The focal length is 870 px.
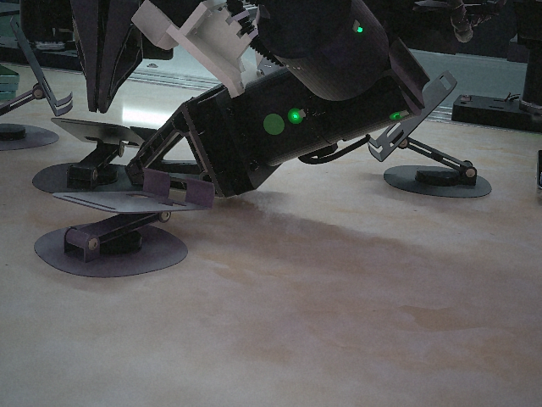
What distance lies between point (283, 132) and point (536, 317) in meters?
0.196

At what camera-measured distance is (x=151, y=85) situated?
3.249ft

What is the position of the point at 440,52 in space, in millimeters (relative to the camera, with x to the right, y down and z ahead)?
(110, -98, 559)

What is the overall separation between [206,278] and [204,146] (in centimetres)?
10.9

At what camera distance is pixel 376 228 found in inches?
22.42

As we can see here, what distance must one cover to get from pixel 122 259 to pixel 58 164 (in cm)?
19.2

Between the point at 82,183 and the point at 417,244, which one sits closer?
the point at 417,244

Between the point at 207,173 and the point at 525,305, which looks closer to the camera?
the point at 525,305

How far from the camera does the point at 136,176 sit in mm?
610

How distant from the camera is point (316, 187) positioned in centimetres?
64.9

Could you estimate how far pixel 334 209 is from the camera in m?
0.603

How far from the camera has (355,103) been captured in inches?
21.02

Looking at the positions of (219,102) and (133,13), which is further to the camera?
(133,13)

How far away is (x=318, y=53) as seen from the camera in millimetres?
463

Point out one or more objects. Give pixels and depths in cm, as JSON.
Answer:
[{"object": "phone stand", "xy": [91, 245], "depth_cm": 47.5}]

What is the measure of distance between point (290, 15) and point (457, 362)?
20.8 centimetres

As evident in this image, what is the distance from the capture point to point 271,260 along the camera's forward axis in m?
0.503

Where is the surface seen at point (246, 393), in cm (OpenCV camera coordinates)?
(-1.0, 7.9, 36.1)
